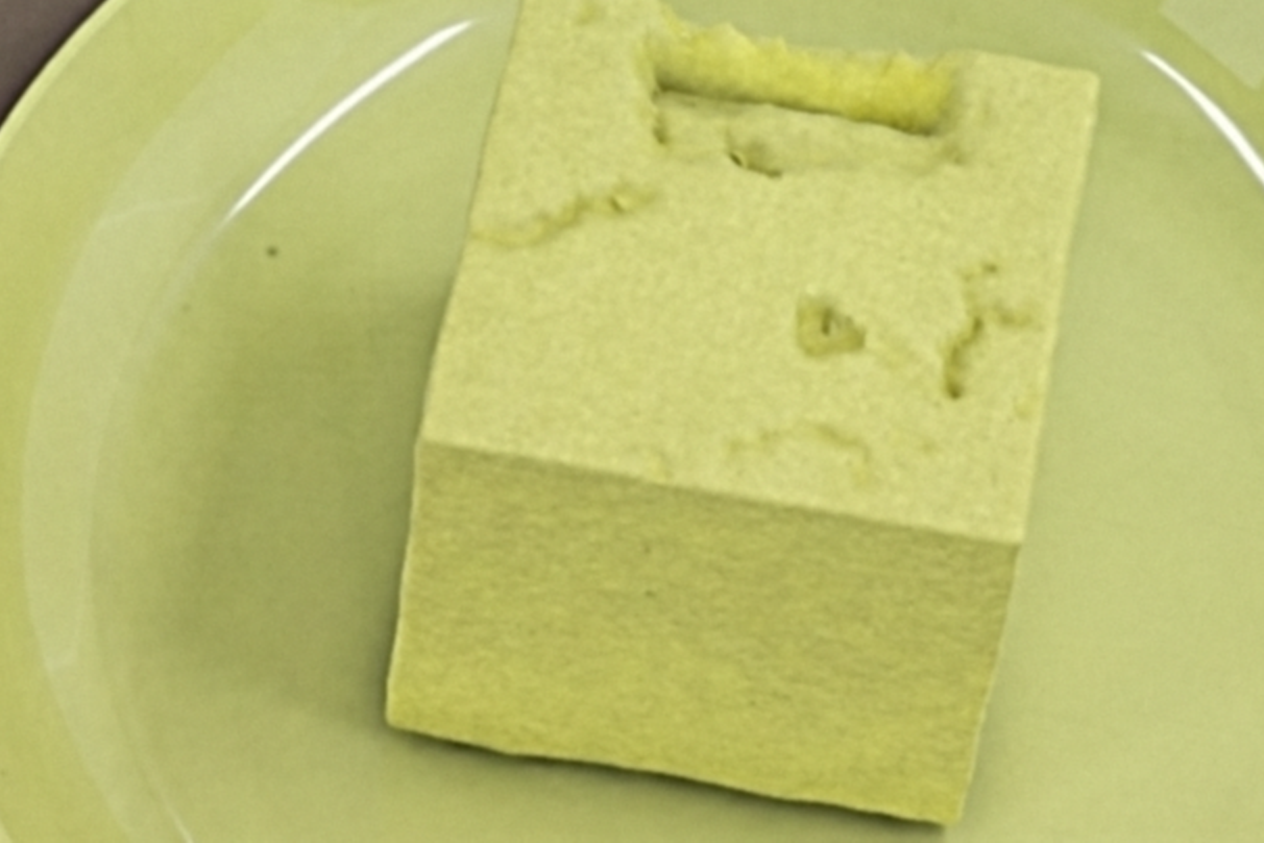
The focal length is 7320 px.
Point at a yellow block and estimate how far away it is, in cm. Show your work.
Position in the image: (751, 236)
Endpoints: (666, 773), (805, 46)
Apparent size = sqrt((805 - 666)^2 + (773 - 46)^2) = 740 px
Real size: about 7.9 cm
Distance = focal length * real size / apparent size = 7320 * 7.9 / 740 = 78.1 cm
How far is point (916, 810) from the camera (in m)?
0.774
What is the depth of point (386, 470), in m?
0.796
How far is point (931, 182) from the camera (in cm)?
75.3
